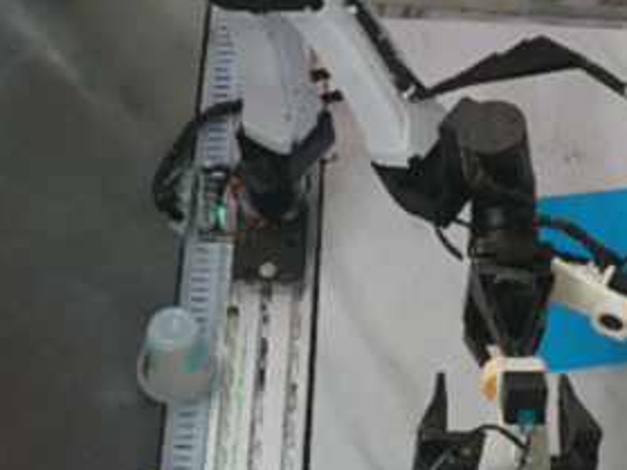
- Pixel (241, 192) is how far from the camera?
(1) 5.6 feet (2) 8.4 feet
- (1) 5.6 feet
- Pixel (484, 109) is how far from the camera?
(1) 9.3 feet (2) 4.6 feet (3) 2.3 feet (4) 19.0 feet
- (2) 4.6 feet
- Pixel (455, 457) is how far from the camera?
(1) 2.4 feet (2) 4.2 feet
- (2) 4.2 feet
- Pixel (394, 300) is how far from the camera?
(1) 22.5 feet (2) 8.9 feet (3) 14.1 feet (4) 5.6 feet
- (4) 5.6 feet
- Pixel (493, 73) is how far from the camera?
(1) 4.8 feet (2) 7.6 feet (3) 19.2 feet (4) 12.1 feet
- (1) 4.8 feet
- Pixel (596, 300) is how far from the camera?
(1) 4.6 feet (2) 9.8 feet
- (1) 4.6 feet
